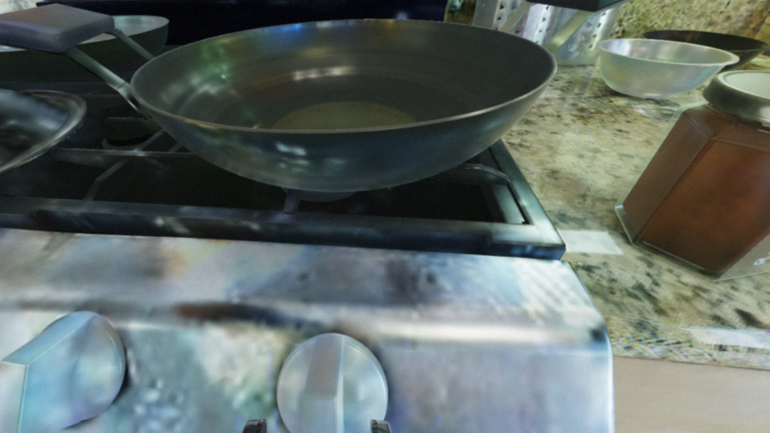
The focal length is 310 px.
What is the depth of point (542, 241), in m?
0.17
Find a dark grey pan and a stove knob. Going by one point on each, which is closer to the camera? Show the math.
Dark grey pan: pixel (227, 99), depth ≈ 27.2 cm
Stove knob: pixel (349, 378), depth ≈ 13.2 cm
Comparison: 13.2 < 27.2
Answer: stove knob
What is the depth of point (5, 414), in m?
0.12
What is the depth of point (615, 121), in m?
0.35
